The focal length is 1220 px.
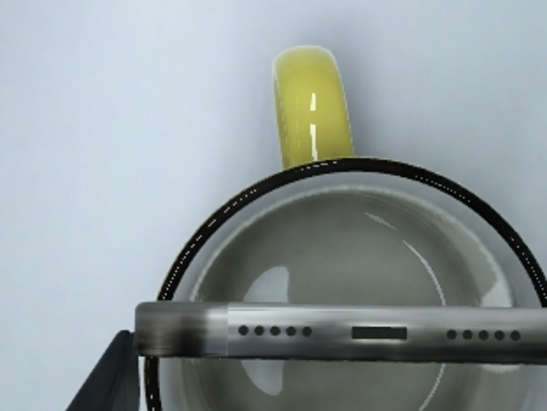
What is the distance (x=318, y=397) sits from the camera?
0.35 metres

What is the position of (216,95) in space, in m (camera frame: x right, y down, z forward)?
(-0.017, -0.033, 0.365)

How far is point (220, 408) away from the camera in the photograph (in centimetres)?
35.1

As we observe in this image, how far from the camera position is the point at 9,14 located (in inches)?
14.35

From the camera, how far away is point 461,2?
0.37 meters

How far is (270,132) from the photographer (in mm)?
366

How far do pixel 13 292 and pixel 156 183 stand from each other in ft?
0.17

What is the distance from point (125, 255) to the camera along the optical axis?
14.36 inches

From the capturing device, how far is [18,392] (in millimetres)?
364

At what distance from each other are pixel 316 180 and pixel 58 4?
0.12 metres

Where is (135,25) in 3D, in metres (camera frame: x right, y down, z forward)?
(-0.041, -0.054, 0.365)

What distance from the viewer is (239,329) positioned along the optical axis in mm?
177

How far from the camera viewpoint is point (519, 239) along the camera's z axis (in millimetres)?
278

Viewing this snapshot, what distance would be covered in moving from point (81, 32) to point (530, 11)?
0.14 metres

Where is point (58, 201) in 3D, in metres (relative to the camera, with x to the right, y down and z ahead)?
(-0.064, -0.001, 0.365)
